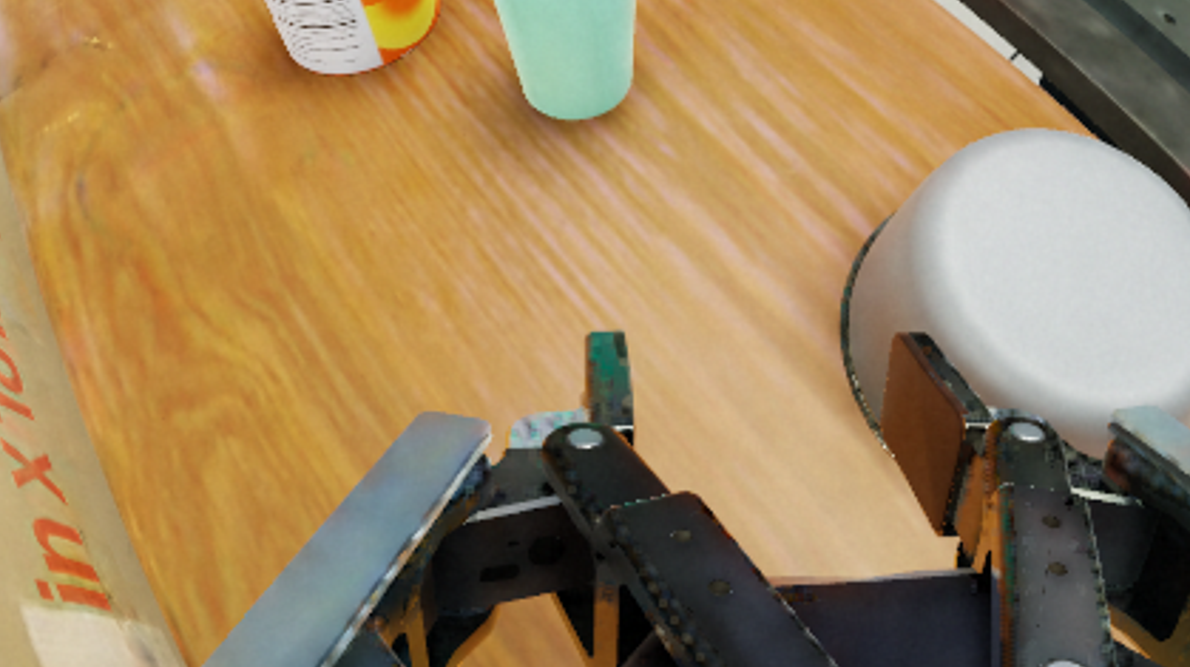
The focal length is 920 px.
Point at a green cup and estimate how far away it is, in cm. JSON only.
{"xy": [569, 15], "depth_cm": 25.7}
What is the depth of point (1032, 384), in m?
0.20
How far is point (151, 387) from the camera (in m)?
0.28
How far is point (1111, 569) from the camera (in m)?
0.12
